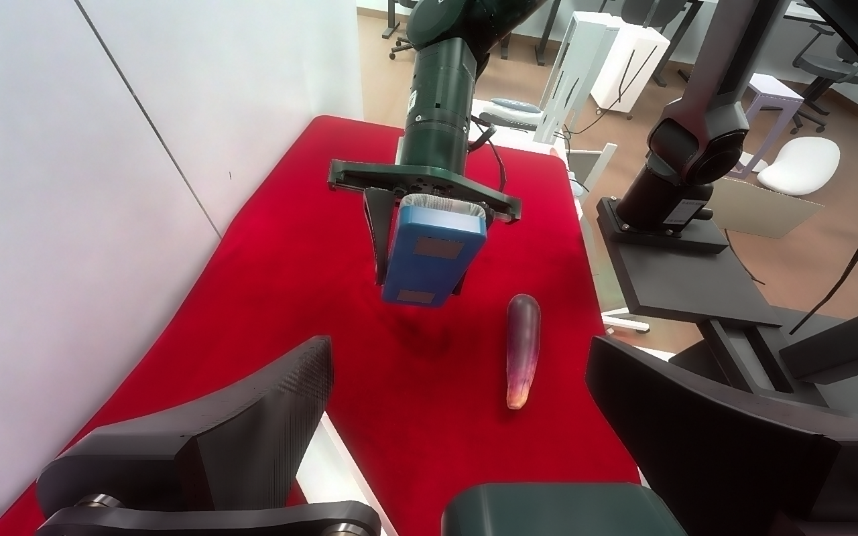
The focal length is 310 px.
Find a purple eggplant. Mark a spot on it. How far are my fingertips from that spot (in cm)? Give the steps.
Where the fingertips would meet: pixel (460, 356), depth ≈ 12.4 cm
Purple eggplant: pixel (529, 308), depth ≈ 41.3 cm
Ahead = object depth - fingertip depth = 41.3 - 12.4 = 28.9 cm
Right of the fingertips ≈ 12.0 cm
Down from the fingertips ≈ 1.9 cm
Total distance = sqrt(ahead^2 + right^2 + down^2) = sqrt(28.9^2 + 12.0^2 + 1.9^2) = 31.3 cm
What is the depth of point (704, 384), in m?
0.081
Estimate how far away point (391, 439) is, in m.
0.340
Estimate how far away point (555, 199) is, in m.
0.641
